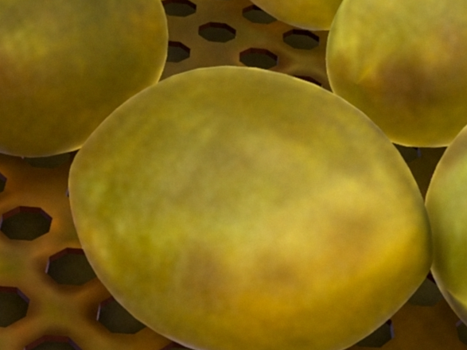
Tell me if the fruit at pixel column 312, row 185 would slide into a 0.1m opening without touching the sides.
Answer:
yes
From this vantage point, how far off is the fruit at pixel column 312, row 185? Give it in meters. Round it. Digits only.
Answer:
0.17
